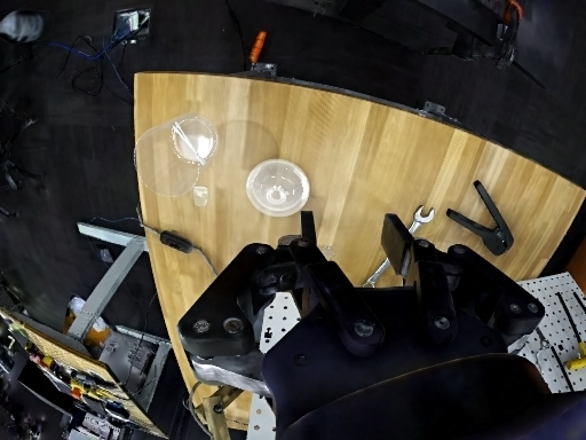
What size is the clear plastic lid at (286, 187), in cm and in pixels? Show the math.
Real size ~ 9.3 cm
Edge pixels: (246, 187), (310, 187)
Apparent size = 310 - 246 = 64 px
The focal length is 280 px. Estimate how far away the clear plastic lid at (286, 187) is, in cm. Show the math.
Distance from the camera = focal length * real size / apparent size = 280 * 9.3 / 64 = 40.7 cm
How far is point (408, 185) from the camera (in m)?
0.396
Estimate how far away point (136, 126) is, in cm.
36.2
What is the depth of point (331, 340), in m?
0.076
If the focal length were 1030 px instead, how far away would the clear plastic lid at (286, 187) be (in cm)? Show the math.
Distance from the camera = focal length * real size / apparent size = 1030 * 9.3 / 64 = 149.7 cm
